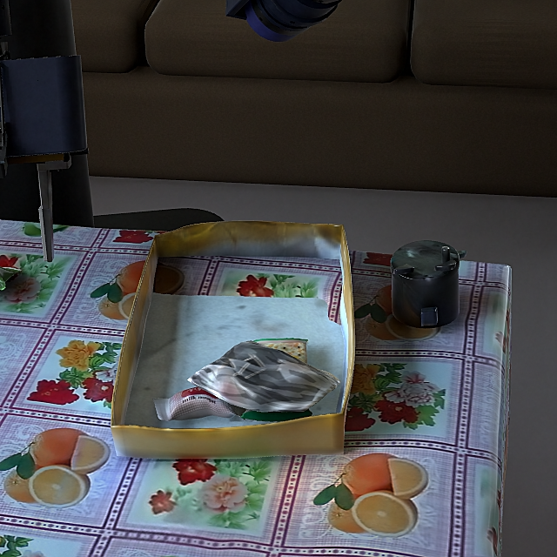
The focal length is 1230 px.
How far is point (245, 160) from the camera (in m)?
2.917
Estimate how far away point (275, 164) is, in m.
2.913
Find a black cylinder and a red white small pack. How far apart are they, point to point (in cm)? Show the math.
Black cylinder: at (421, 296), depth ≈ 108.9 cm
Red white small pack: at (197, 400), depth ≈ 99.8 cm
Difference across the image ≈ 20.9 cm
Depth difference = 108.9 - 99.8 = 9.1 cm
Distance = √(difference across the image² + depth difference²) = √(20.9² + 9.1²) = 22.8 cm
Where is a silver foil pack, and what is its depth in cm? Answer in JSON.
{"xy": [250, 364], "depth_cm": 100.3}
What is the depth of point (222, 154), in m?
2.916
